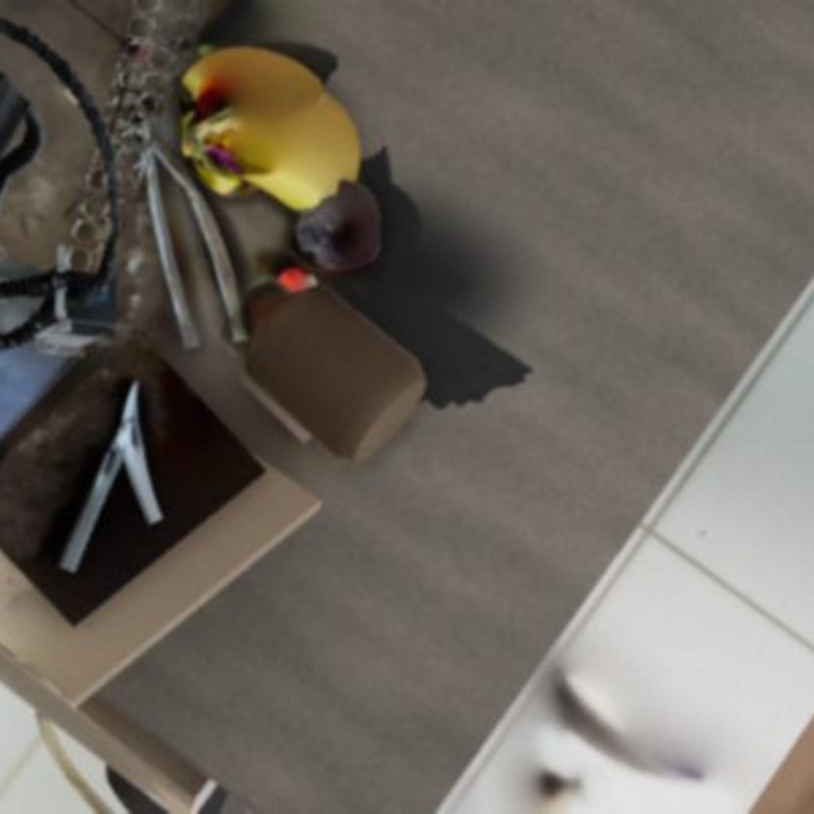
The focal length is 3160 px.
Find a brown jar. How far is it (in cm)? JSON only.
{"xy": [340, 410], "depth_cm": 175.6}
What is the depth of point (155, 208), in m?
1.817
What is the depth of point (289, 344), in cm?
176.3
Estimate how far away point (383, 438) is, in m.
1.800
